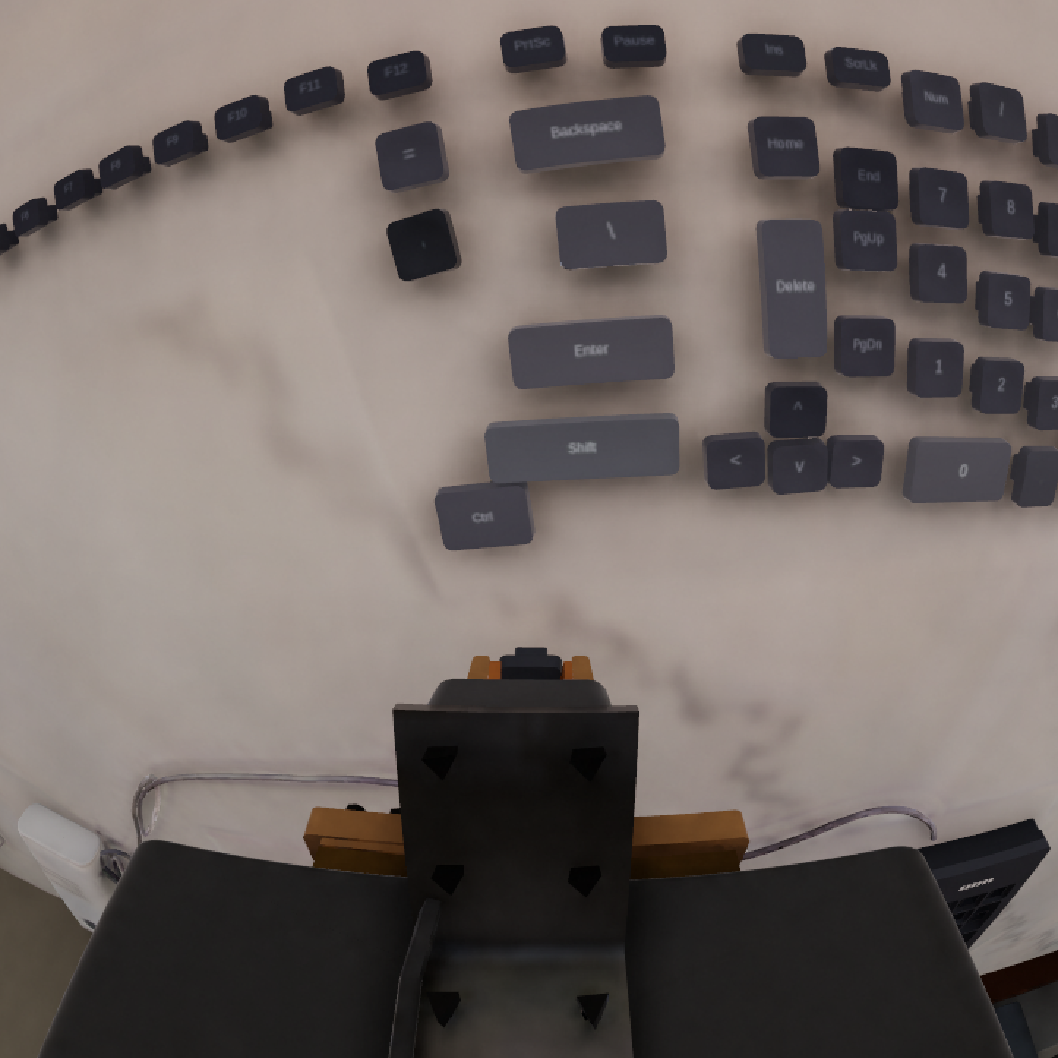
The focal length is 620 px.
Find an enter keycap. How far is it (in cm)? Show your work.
Pixel: (555, 346)
Edge pixels: (511, 357), (673, 345)
Size in pixels = sqrt((673 - 511)^2 + (357 - 345)^2) = 162 px
Actual size: about 3.9 cm
Depth = focal length * actual size / size in pixels = 620 * 3.9 / 162 = 14.9 cm
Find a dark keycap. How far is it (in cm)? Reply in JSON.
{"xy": [423, 243], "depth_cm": 13.4}
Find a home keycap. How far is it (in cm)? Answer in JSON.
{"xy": [790, 148], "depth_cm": 11.6}
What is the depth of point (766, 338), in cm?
13.9
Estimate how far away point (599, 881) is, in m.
0.066
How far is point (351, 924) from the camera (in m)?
0.072
